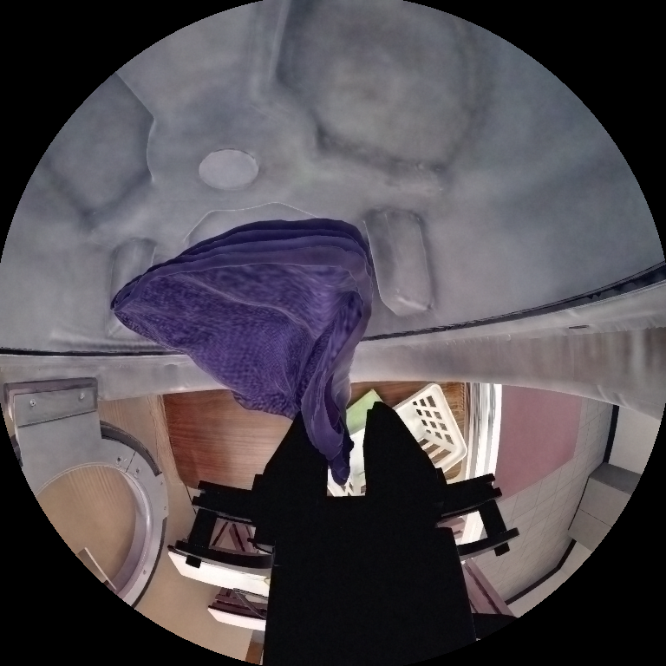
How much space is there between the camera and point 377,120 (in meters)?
0.07

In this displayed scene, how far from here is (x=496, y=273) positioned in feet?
0.27

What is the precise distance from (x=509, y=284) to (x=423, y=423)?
0.25 metres

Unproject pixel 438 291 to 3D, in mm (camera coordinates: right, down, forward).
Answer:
(60, -23, 123)

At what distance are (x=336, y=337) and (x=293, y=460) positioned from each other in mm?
38

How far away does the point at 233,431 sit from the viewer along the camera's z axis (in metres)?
0.28

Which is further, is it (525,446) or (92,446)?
(525,446)

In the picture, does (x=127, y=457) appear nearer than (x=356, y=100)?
No

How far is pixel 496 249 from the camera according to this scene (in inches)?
3.13

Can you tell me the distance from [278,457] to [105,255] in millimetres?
167

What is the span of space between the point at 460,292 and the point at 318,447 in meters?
0.10

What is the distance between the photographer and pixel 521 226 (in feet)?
0.20

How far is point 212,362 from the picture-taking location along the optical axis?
99 mm

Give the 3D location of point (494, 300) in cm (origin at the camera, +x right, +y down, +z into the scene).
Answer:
(7.2, -1.4, 8.6)

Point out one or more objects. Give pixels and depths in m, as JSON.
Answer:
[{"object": "white basket", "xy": [443, 409], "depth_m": 0.218}, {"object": "washing machine", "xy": [584, 329], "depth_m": 0.045}, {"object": "purple towel", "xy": [294, 326], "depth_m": 0.079}]

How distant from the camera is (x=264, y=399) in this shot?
125mm

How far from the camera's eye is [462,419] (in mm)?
281

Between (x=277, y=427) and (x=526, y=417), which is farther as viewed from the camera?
(x=526, y=417)
